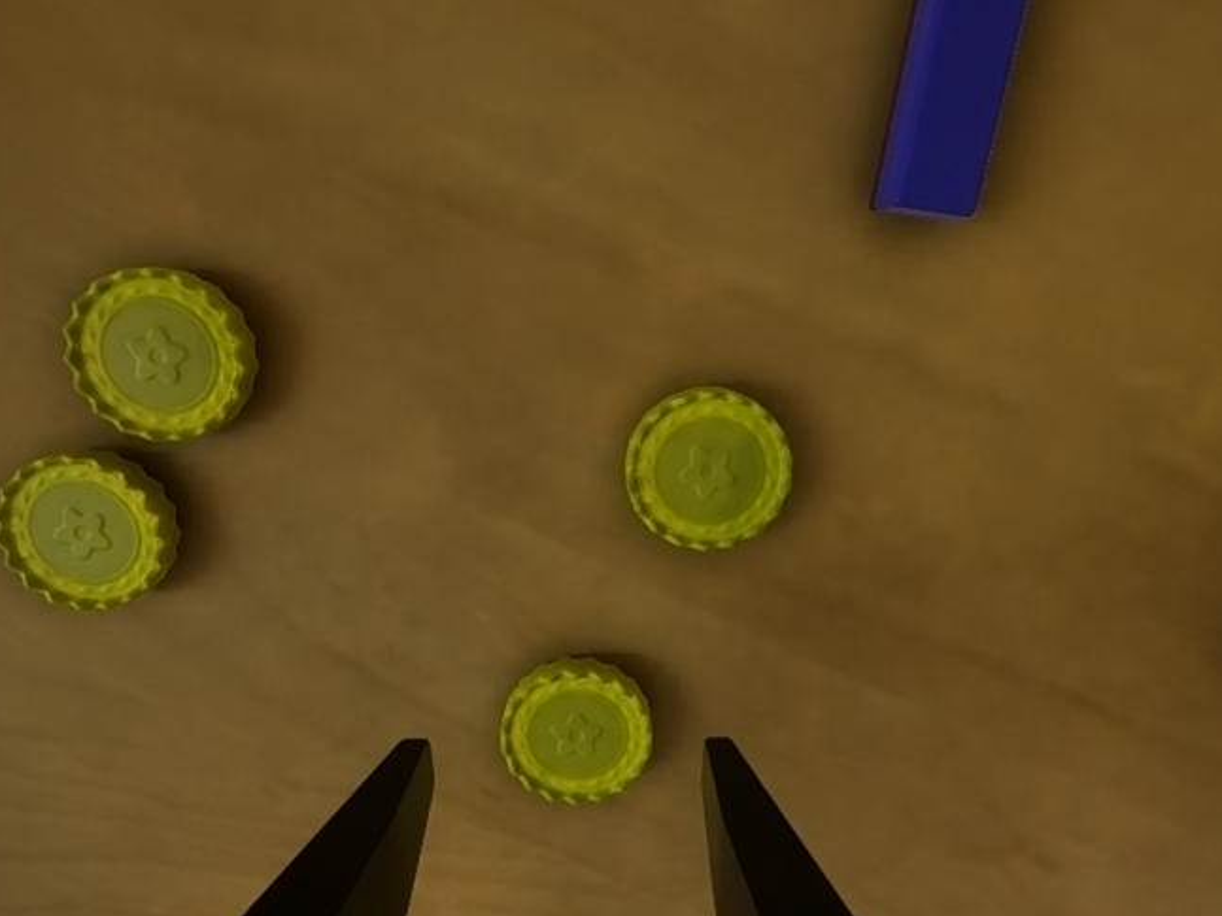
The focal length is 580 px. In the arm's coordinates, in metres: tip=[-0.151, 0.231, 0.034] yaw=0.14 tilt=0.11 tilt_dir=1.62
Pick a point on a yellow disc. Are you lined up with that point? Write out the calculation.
Yellow disc: at (563, 737)
Going straight down, the gripper lands at: (577, 633)
Gap right in the picture: about -0.003 m
Gap up in the picture: about -0.021 m
Picture right, in the arm's axes = (cos(yaw), sin(yaw)) = (cos(0.14), sin(0.14)) = (0.990, 0.140)
Picture up, in the arm's axes = (-sin(yaw), cos(yaw)) = (-0.140, 0.990)
Move = gap right * picture right + gap up * picture up = -0.003 * (0.990, 0.140) + (-0.021) * (-0.140, 0.990) = (0.000, -0.021) m
Goal = tip + move = (-0.151, 0.231) + (0.000, -0.021) = (-0.151, 0.210) m
Distance to move = sqrt(0.000^2 + (-0.021)^2) = 0.021 m
Lined up (within 0.02 m)? 0.021 >= 0.02, so no
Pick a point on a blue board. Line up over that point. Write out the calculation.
Blue board: at (962, 23)
Going straight down, the gripper lands at: (577, 633)
Gap right in the picture: about 0.063 m
Gap up in the picture: about 0.114 m
Picture right, in the arm's axes = (cos(yaw), sin(yaw)) = (cos(0.14), sin(0.14)) = (0.990, 0.140)
Picture up, in the arm's axes = (-sin(yaw), cos(yaw)) = (-0.140, 0.990)
Move = gap right * picture right + gap up * picture up = 0.063 * (0.990, 0.140) + 0.114 * (-0.140, 0.990) = (0.046, 0.122) m
Goal = tip + move = (-0.151, 0.231) + (0.046, 0.122) = (-0.105, 0.353) m
Distance to move = sqrt(0.046^2 + 0.122^2) = 0.130 m
Lined up before moving (within 0.02 m)? 0.130 >= 0.02, so no
